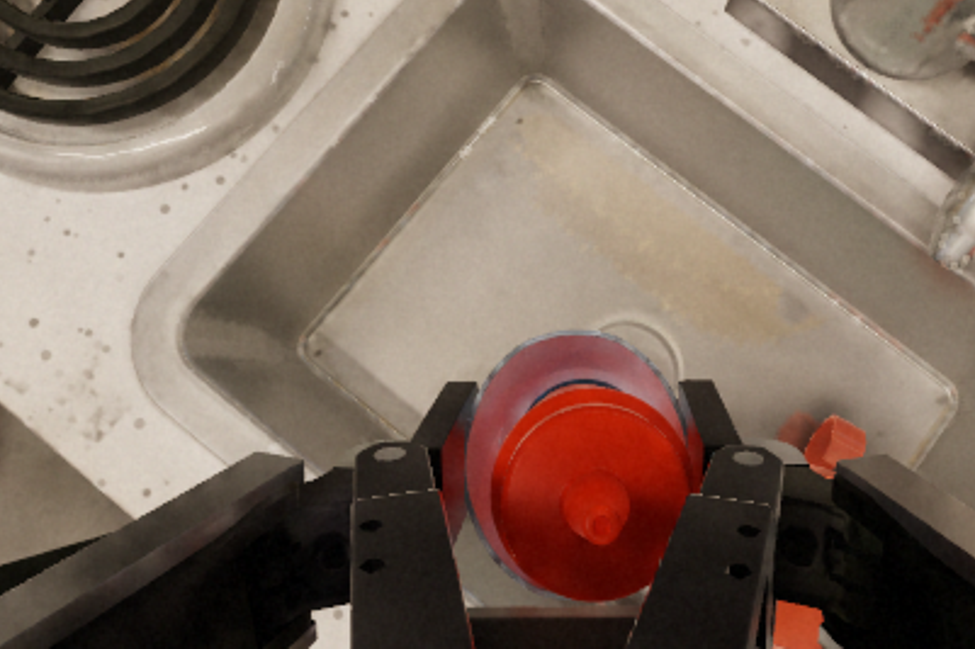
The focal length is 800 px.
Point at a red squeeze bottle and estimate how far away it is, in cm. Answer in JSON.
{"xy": [589, 467], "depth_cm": 12.5}
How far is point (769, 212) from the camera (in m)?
0.281
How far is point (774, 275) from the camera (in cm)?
30.2
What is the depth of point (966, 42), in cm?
20.2
